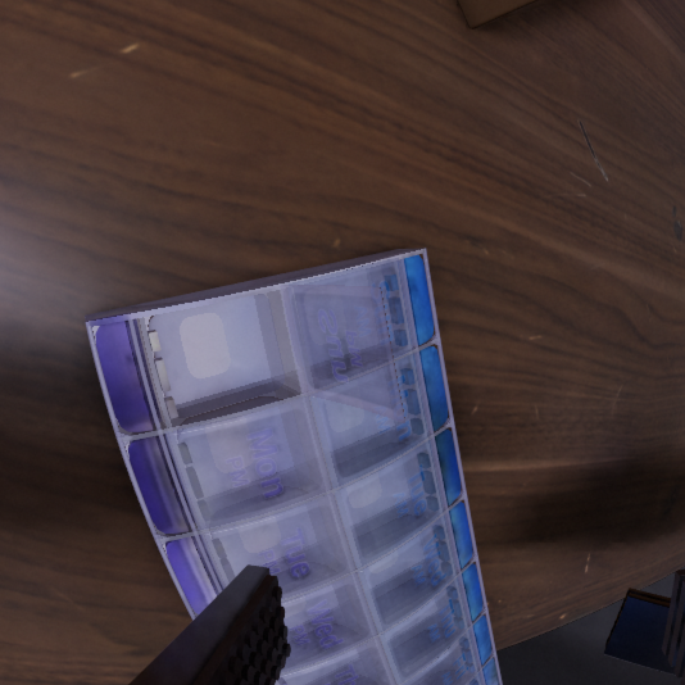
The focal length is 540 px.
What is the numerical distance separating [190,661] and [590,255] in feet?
0.819

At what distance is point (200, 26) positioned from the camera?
0.147 metres

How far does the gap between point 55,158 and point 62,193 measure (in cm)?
1.0

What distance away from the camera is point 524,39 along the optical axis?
211 mm

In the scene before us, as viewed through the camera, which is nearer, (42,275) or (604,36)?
(42,275)

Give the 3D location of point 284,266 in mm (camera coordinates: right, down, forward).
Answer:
(-19, -24, 174)

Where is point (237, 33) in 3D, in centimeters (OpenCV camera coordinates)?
(-3.9, -9.7, 15.3)

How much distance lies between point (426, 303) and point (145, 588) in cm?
13.8

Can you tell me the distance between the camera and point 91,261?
14.5 centimetres

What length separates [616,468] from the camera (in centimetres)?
28.3

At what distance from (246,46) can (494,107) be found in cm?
11.2

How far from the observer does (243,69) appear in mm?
156

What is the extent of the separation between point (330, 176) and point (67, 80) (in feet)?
0.305

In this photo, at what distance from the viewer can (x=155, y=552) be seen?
0.163 metres

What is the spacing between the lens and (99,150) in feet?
0.460

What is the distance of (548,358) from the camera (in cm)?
24.0

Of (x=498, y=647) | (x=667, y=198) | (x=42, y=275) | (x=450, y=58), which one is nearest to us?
(x=42, y=275)

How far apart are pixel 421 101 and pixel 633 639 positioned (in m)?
0.211

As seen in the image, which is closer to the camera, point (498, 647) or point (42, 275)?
point (42, 275)

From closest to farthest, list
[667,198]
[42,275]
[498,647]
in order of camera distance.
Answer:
[42,275], [498,647], [667,198]

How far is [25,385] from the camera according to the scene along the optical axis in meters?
0.140

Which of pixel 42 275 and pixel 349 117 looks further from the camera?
pixel 349 117

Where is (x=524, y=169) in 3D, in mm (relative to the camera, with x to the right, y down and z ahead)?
(80, -76, 220)
